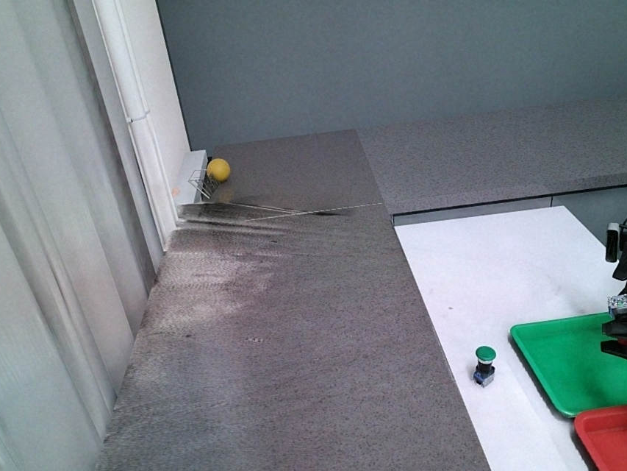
The distance of the spot at pixel (357, 265) from the green button located at (483, 356) is about 37.5 cm.
The distance from the camera to the green button located at (483, 356) is 101.9 cm.
The spot at pixel (559, 333) is at a depth of 115.5 cm.
The range from the camera to the spot at pixel (248, 464) is 85.1 cm.
For the spot at pixel (200, 263) versus the spot at pixel (442, 402), the deeper object is the spot at pixel (200, 263).
